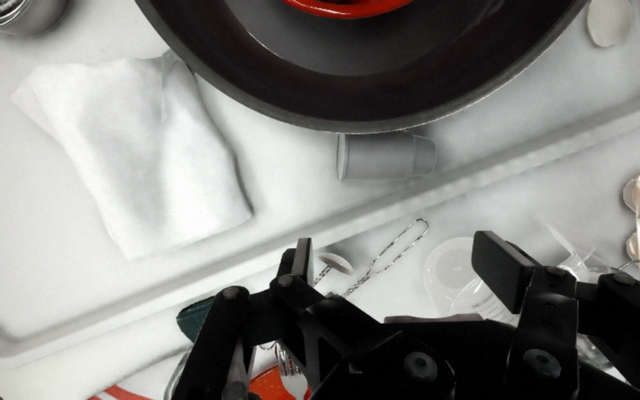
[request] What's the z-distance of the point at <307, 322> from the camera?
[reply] Around 9.1 centimeters.
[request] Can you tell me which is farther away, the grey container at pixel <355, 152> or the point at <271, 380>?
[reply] The point at <271, 380> lies farther out.
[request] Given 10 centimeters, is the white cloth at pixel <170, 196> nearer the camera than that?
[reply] no
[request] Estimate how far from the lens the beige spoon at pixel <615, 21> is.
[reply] Close to 23.3 centimeters.
